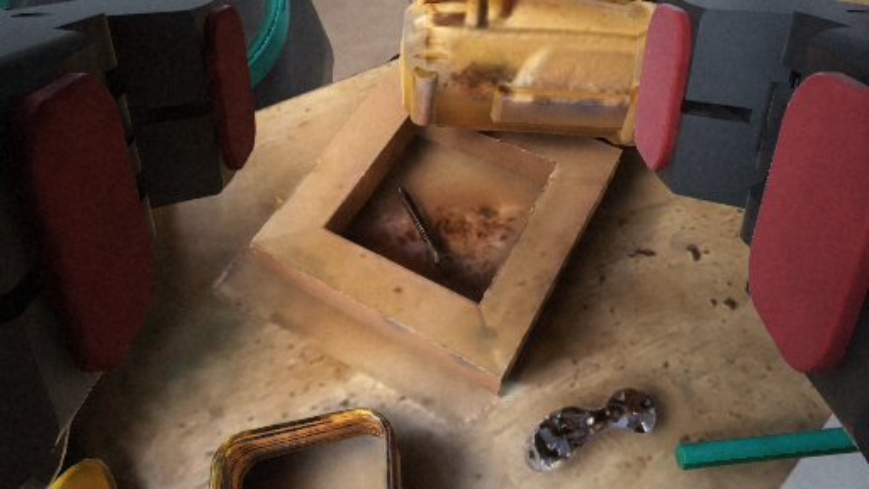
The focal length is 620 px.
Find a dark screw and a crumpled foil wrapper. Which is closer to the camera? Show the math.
Dark screw: pixel (440, 265), depth ~ 22.4 cm
Crumpled foil wrapper: pixel (564, 432), depth ~ 18.9 cm
Depths: 18.9 < 22.4
Closer to the camera: crumpled foil wrapper
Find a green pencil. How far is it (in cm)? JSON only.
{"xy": [783, 445], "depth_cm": 18.5}
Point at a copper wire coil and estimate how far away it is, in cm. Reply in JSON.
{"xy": [235, 457], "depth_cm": 17.6}
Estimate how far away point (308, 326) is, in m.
0.216
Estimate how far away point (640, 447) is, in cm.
19.4
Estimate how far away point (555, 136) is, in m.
0.241
